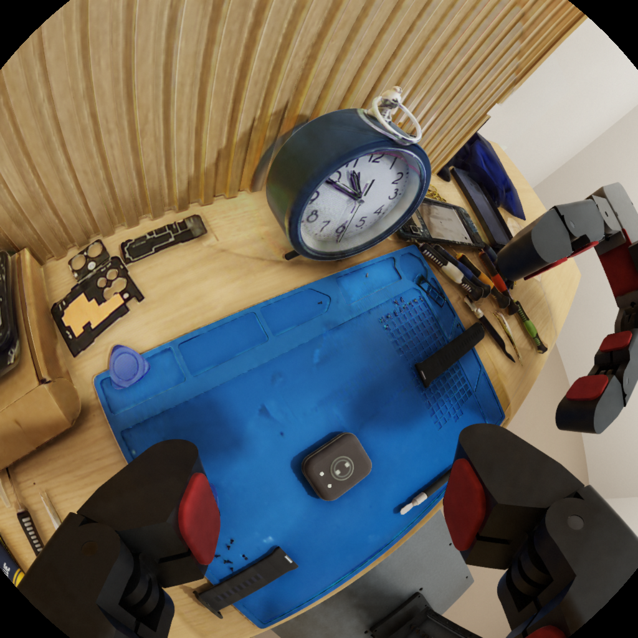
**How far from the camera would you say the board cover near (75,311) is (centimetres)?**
14.8 centimeters

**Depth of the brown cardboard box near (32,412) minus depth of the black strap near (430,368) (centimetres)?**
-13.7 centimeters

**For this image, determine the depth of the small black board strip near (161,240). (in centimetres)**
18.8 centimeters

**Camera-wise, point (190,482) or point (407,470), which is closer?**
Point (190,482)

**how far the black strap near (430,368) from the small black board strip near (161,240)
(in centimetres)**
25.1 centimeters

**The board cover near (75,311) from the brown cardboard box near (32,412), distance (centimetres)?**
8.0 centimeters

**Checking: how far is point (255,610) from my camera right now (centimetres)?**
12.0 centimeters

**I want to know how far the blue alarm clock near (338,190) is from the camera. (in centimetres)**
17.1 centimeters

